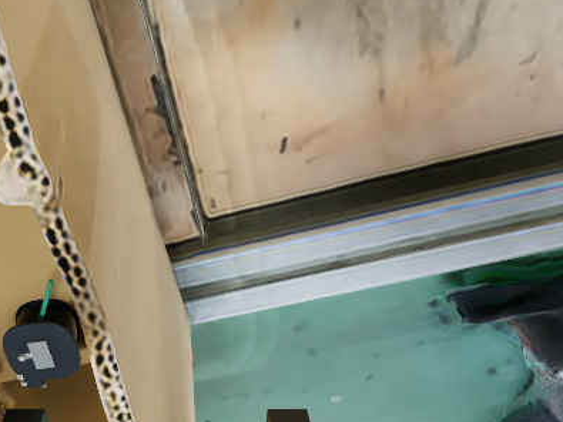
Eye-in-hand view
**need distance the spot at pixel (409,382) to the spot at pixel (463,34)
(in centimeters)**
~21.9 centimeters

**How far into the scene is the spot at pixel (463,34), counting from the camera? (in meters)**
0.373 meters from the camera.

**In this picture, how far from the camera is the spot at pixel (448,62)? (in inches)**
Somewhere near 14.9 inches.

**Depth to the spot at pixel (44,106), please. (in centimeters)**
The spot at pixel (44,106) sits about 19.9 centimeters away.

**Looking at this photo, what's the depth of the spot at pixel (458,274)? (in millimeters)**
It's roughly 457 millimeters from the lens.

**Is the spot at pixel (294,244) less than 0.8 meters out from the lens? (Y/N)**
Y

